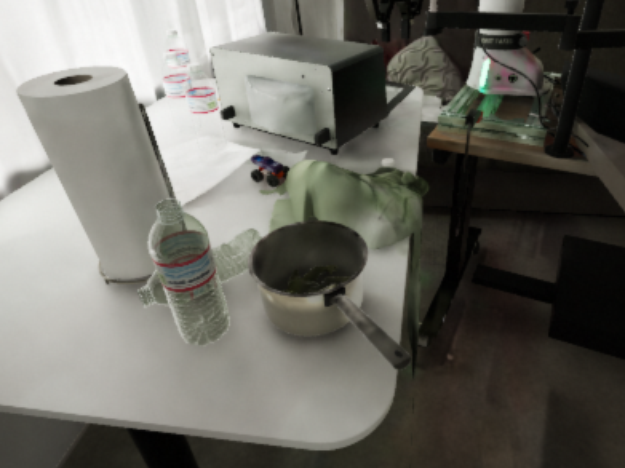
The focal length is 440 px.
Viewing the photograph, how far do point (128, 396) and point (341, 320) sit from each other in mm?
252

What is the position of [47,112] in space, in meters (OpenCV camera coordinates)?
(-0.291, -0.139, 0.534)

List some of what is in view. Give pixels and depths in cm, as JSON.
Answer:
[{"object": "green cloth", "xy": [349, 195], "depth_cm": 75.4}, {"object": "paper towel roll", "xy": [103, 107], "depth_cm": 54.6}, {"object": "oven", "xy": [328, 88], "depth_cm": 88.8}, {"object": "clear bottle", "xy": [199, 313], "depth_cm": 54.7}, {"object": "saucepan", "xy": [346, 253], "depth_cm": 63.8}]

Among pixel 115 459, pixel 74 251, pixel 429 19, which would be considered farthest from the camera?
pixel 115 459

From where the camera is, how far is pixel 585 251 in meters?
1.41

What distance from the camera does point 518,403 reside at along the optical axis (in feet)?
4.10

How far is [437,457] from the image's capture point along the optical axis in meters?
1.17

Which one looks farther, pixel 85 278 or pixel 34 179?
pixel 34 179

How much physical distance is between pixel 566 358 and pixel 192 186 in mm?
1245

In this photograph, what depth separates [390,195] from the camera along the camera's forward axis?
2.521 ft

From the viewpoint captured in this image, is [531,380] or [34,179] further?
[531,380]

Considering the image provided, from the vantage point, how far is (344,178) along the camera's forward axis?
30.07 inches

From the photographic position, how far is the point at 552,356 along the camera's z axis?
1356 millimetres

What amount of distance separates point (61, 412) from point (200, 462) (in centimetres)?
82.3

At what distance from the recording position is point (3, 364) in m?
0.60

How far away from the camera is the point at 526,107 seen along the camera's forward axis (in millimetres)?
1143

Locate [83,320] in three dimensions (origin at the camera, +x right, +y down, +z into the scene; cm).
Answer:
(-29.8, 11.3, 64.8)

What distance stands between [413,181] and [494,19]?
31.1 centimetres
